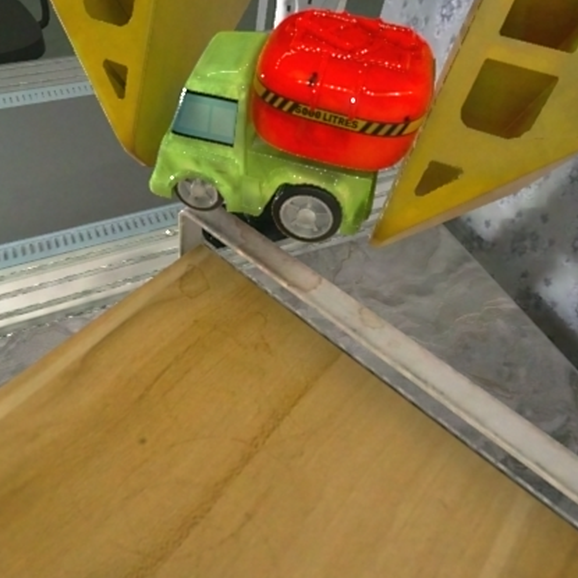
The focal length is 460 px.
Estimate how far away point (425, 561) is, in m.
0.128
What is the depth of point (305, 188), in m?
0.085
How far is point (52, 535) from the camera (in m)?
0.125
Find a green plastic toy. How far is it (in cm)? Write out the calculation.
Pixel: (238, 138)
Edge pixels: (186, 82), (408, 152)
Size in the image = sqrt((408 - 186)^2 + (152 - 82)^2) = 233 px
True size ≈ 4.0 cm
Depth = focal length * true size / size in the image = 460 * 4.0 / 233 = 7.9 cm
